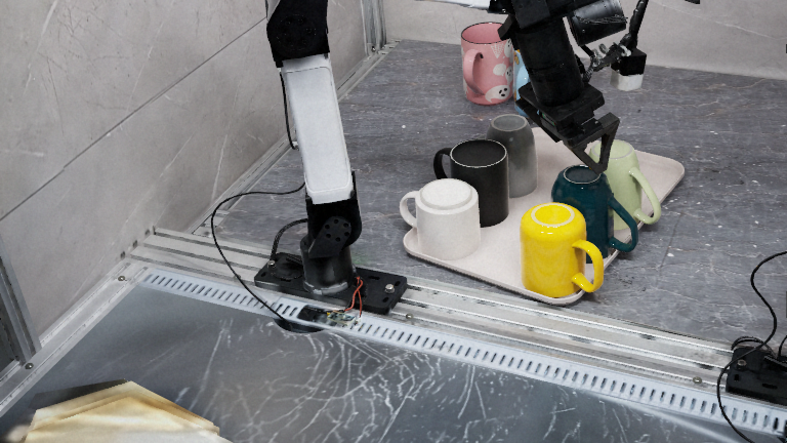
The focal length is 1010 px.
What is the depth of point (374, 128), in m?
1.690
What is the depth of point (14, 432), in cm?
114.6
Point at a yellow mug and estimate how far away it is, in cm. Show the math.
Location: (554, 242)
Edge pixels: (561, 203), (561, 296)
Size in pixels = 296 - 203 = 93 px
Physical size: about 11.7 cm
Depth = focal length * physical size / size in pixels = 1010 * 11.7 / 93 = 127.1 cm
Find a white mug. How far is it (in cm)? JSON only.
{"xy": [444, 201], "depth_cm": 133.1}
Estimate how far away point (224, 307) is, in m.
1.312
